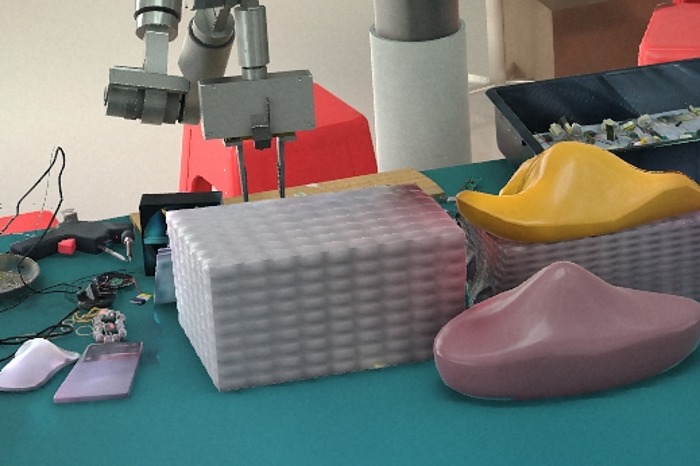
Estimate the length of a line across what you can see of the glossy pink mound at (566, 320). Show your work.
Actual span ≈ 17.9 cm
Opposite edges: (558, 261), (578, 394)
Span in the image = √((578 − 558)² + (394 − 261)²) = 134 px
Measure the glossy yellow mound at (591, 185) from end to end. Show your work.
Actual span ≈ 31.6 cm
Opposite edges: (458, 208), (679, 171)
Span in the image = √((679 − 458)² + (208 − 171)²) = 224 px
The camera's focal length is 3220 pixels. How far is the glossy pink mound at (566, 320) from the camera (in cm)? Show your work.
Distance from the camera = focal length × actual span ÷ span in the image = 3220 × 17.9 ÷ 134 = 430.1 cm
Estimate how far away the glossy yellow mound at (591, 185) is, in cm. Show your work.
Distance from the camera = focal length × actual span ÷ span in the image = 3220 × 31.6 ÷ 224 = 454.2 cm
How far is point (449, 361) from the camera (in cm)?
424.3
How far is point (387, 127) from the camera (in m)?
5.312
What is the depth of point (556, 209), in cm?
443.0
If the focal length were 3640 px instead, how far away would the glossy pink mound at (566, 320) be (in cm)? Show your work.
Distance from the camera = focal length × actual span ÷ span in the image = 3640 × 17.9 ÷ 134 = 486.2 cm
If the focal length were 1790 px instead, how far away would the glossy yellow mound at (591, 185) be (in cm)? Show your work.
Distance from the camera = focal length × actual span ÷ span in the image = 1790 × 31.6 ÷ 224 = 252.5 cm
